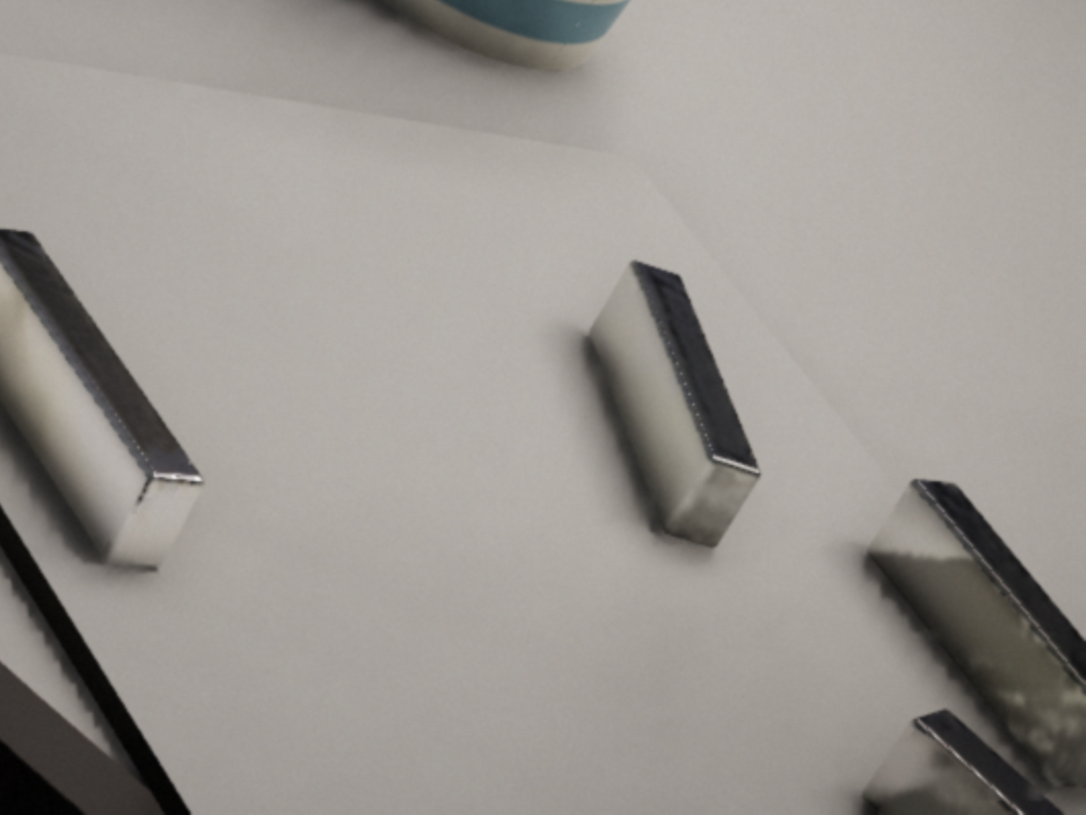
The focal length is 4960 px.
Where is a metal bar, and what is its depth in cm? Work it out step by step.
Pixel: (21, 349)
Endpoints: (20, 430), (122, 361)
Span in pixels = √((122 - 20)² + (430 - 361)²) = 123 px
Physical span ≈ 1.9 cm
Depth = focal length · physical span / span in pixels = 4960 · 1.9 / 123 = 76.6 cm
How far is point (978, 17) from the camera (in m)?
1.094
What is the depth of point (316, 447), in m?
0.784
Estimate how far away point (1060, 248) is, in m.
1.006
